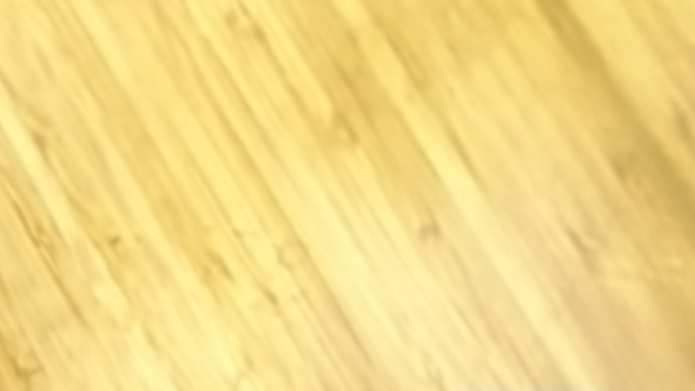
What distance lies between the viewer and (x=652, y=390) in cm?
21.4

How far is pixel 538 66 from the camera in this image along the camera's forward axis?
0.750 ft

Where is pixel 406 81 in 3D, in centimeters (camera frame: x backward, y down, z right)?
(-23.8, -3.6, 2.0)

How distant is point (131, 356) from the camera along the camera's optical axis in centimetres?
25.1

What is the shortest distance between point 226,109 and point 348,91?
38 mm

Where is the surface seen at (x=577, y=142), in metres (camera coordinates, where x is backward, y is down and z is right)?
(-0.224, -0.016, 0.071)

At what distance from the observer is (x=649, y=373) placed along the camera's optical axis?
0.703 ft

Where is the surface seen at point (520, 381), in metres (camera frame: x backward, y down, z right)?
(-0.223, 0.056, 0.052)

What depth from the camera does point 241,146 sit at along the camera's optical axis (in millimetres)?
249

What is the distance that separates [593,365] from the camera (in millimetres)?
218

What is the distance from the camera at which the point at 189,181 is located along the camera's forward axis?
9.90 inches

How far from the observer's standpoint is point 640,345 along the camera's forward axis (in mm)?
215

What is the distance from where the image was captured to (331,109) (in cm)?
24.3
